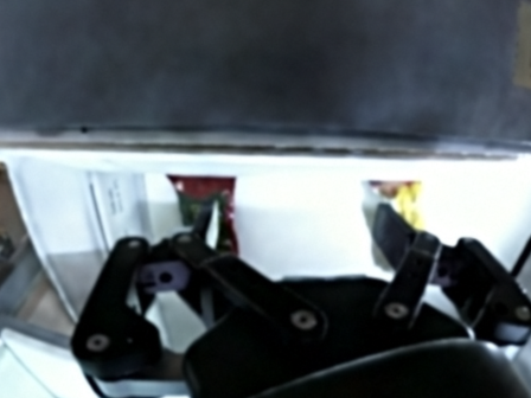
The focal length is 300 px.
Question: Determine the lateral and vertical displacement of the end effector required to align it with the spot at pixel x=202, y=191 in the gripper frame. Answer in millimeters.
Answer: 74 millimeters to the left, 39 millimeters down

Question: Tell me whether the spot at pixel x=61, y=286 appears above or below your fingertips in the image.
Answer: below

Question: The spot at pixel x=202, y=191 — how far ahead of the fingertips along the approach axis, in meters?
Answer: 0.120 meters

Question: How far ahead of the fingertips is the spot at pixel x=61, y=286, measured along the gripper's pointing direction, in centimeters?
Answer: 6.1 centimeters

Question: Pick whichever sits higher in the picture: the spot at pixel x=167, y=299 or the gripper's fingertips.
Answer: the gripper's fingertips

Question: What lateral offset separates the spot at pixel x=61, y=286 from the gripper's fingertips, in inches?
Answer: 9.2 inches to the left

